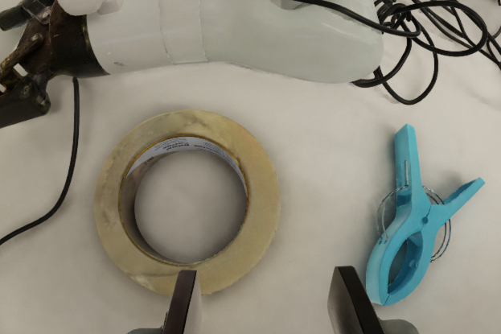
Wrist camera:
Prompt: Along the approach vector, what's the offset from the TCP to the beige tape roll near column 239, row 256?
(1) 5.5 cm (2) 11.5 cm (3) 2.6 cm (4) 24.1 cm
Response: (1)

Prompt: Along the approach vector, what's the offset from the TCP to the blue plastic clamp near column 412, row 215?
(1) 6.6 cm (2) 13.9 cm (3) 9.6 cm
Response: (1)

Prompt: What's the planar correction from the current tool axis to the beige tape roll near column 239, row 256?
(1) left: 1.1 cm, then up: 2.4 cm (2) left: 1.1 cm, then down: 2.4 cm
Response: (2)

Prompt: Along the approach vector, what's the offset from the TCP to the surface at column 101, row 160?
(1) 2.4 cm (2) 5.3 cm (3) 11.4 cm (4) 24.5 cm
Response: (3)

